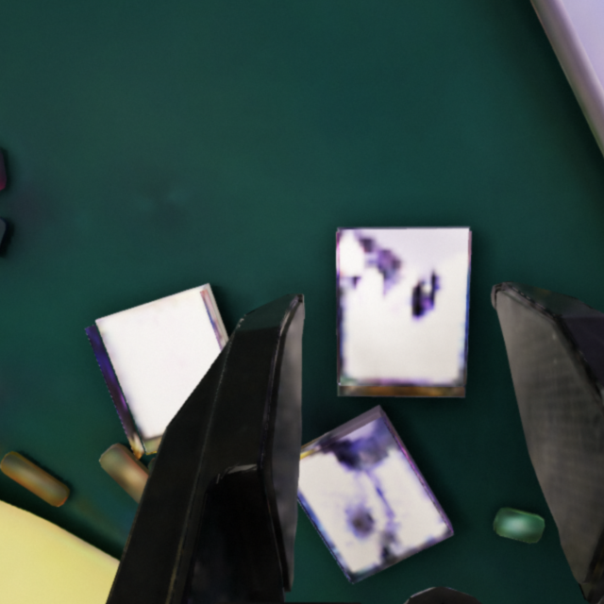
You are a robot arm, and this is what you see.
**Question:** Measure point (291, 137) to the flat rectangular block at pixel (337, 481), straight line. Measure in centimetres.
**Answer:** 7.5cm

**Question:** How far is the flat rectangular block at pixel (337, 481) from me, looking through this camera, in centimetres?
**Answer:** 12.3cm

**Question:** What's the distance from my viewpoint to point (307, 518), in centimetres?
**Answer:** 13.1cm

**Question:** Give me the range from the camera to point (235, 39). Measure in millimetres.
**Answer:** 116mm

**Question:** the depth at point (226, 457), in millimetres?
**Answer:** 59mm

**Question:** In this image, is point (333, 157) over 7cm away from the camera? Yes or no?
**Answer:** Yes

